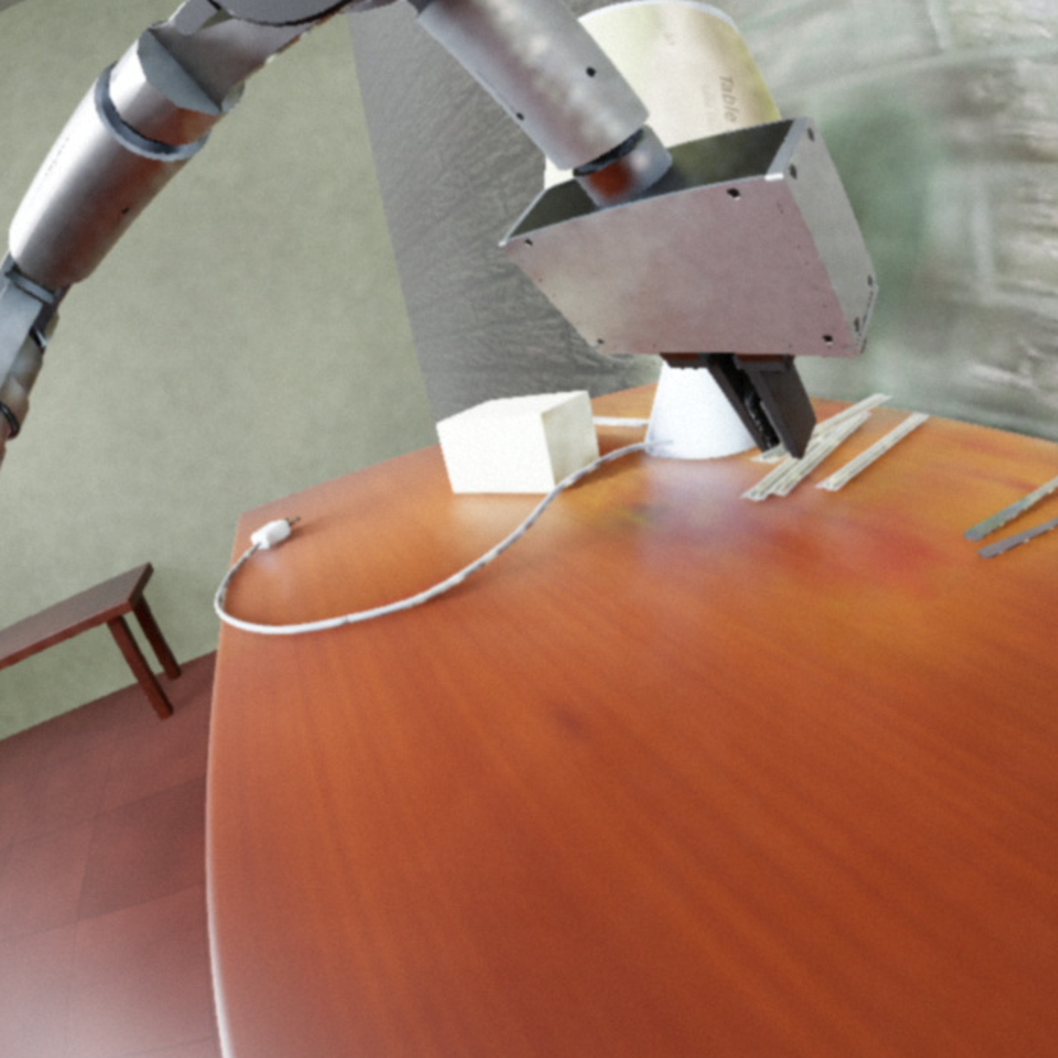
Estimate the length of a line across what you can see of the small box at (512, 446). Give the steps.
True size: about 12.2 cm
Endpoints: (444, 454), (595, 437)
Apparent size = sqrt((595 - 444)^2 + (454 - 437)^2) = 152 px
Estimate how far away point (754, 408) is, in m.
0.279
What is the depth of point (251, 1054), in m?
0.090
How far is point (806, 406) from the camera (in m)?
0.281
